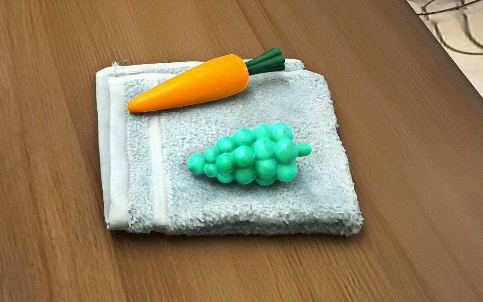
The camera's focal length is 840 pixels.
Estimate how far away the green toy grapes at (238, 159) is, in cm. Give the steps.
Actual size ~ 8.5 cm
Opposite edges: (188, 170), (309, 145)
Apparent size = sqrt((309 - 188)**2 + (170 - 145)**2) = 124 px
Distance = focal length * actual size / apparent size = 840 * 8.5 / 124 = 57.6 cm
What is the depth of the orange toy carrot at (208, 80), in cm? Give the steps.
Actual size ~ 12.8 cm
Opposite edges: (127, 108), (284, 56)
Apparent size = sqrt((284 - 127)**2 + (108 - 56)**2) = 165 px
Distance = focal length * actual size / apparent size = 840 * 12.8 / 165 = 65.2 cm
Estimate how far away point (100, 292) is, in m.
0.528
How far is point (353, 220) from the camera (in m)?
0.569
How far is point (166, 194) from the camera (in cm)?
55.8
